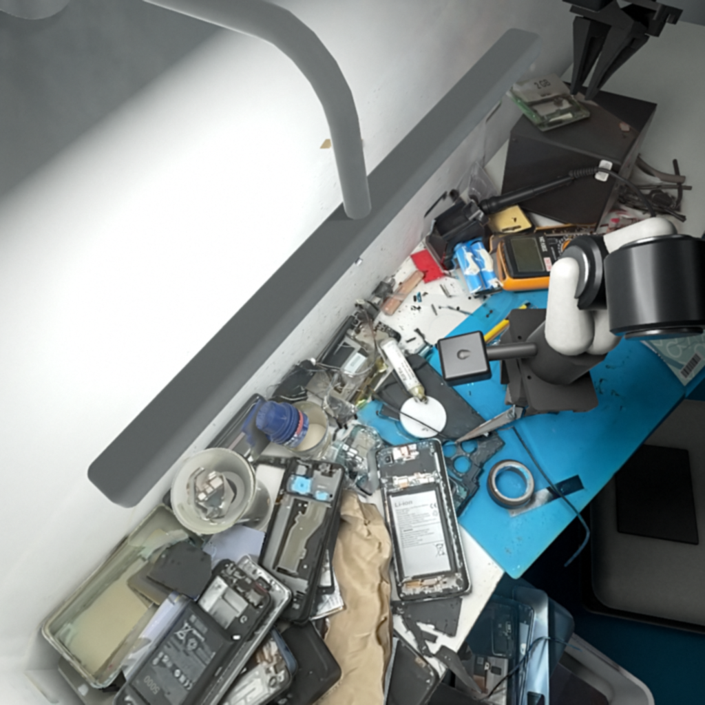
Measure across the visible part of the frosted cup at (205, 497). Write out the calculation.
True span: about 8.4 cm
Endpoints: (180, 522), (244, 459)
Span in pixels = sqrt((244 - 180)^2 + (522 - 459)^2) = 90 px
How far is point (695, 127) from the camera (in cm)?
84.8
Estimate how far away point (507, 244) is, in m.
0.736
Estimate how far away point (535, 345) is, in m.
0.459
